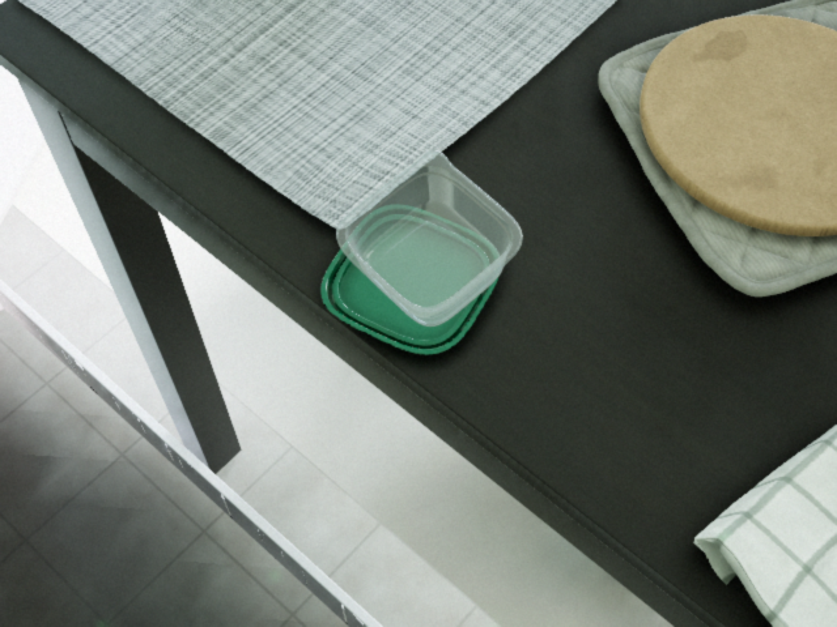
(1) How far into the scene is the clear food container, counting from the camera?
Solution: 66.9 cm
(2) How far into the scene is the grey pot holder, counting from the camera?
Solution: 64.1 cm
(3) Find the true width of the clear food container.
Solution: 8.6 cm
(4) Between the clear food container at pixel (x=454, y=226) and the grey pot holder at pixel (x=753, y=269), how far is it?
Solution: 17.9 cm
